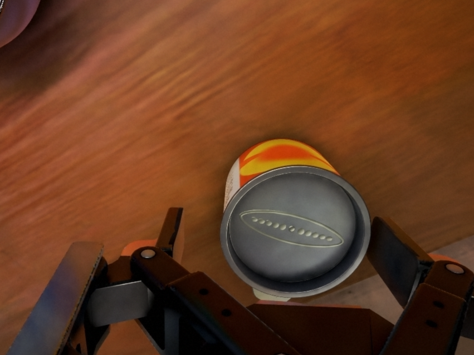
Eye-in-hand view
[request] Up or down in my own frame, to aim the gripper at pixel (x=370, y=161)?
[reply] For pointing at pixel (x=370, y=161), the required vertical shift in the gripper's frame is up.
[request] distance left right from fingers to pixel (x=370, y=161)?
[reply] About 59 millimeters to the right.
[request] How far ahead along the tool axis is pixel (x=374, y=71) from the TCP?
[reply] Roughly 34 millimeters ahead of the tips.
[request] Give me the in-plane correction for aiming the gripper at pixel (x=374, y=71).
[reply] That's 54 millimeters to the right and 69 millimeters up.
